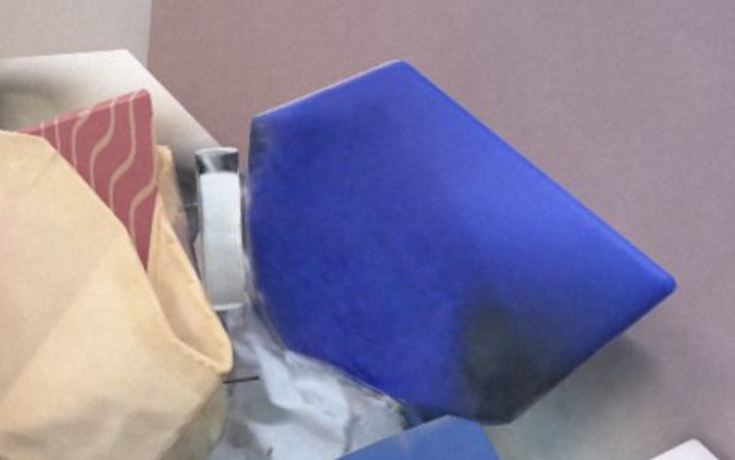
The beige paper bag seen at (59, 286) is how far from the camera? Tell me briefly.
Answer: 468 mm or so.
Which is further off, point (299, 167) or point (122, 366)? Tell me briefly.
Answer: That's point (299, 167).
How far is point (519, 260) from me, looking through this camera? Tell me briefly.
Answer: It's 448 mm away.
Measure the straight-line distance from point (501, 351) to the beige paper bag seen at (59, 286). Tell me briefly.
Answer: About 242 mm.
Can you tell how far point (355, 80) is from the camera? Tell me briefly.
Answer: Maybe 523 mm.
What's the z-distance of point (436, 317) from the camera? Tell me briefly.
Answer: Its depth is about 493 mm.
